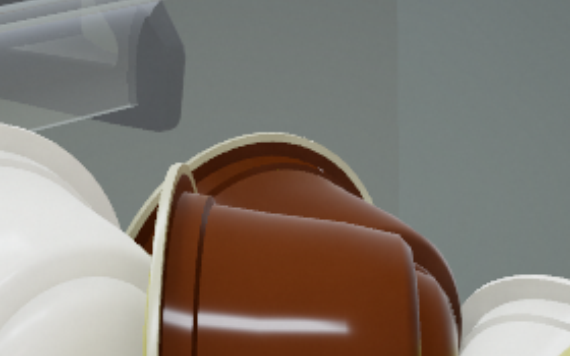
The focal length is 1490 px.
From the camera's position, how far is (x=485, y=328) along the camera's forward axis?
8.39 inches

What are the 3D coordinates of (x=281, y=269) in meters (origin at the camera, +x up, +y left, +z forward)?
(-0.010, 0.000, 0.163)

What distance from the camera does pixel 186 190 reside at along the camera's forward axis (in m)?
0.179

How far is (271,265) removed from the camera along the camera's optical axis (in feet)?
0.534

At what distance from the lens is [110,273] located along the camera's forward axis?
178mm

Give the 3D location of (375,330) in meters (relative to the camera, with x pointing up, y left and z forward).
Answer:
(-0.016, -0.010, 0.159)

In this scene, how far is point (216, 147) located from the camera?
0.219 m

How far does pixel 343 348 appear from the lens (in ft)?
0.517

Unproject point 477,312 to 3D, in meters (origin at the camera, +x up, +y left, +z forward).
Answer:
(-0.020, -0.028, 0.218)

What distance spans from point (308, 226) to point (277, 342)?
0.019 m

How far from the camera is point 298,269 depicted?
0.534ft

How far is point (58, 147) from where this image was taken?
202mm

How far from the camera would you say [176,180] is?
0.555ft
